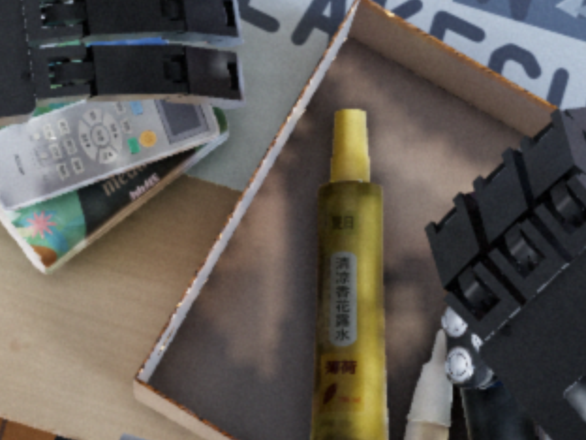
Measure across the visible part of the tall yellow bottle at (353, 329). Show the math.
Actual size ≈ 4.1 cm
Edges: (315, 329), (385, 329)
Size in pixels = 385 - 315 = 70 px
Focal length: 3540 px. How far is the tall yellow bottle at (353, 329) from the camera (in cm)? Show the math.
Depth = focal length · actual size / size in pixels = 3540 · 4.1 / 70 = 207.3 cm
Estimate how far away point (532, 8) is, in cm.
214.0
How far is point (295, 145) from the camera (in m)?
2.118
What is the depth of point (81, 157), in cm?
205.2
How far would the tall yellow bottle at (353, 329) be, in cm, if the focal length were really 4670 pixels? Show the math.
Depth = focal length · actual size / size in pixels = 4670 · 4.1 / 70 = 273.5 cm
